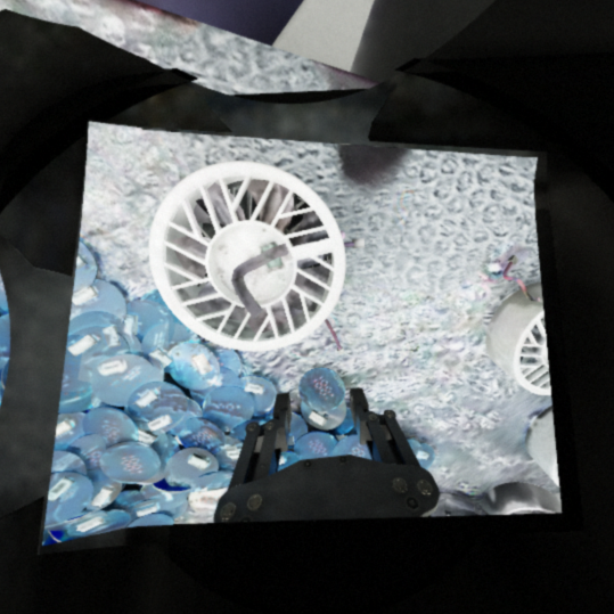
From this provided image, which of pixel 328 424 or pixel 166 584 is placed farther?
pixel 328 424

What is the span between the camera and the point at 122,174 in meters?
0.136

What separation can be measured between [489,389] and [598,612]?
0.231 m

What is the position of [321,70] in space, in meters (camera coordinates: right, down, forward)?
(0.009, -0.119, 0.118)

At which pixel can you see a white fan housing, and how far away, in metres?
(258, 260), 0.098 metres

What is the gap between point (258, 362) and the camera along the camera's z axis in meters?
0.178

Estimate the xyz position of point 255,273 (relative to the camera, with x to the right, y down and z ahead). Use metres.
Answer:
(-0.020, -0.015, 0.107)

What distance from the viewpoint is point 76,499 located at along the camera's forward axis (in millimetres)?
169

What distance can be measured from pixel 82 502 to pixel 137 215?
0.177 metres

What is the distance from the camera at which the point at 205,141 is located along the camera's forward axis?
0.426 feet

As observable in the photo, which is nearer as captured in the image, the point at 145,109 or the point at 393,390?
the point at 145,109

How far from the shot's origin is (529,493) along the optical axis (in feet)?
0.686

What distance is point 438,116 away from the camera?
13mm

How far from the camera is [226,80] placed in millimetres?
120

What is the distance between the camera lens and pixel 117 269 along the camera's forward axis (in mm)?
154

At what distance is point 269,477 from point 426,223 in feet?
0.518

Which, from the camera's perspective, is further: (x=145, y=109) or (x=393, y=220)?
(x=393, y=220)

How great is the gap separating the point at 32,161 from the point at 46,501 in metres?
0.016
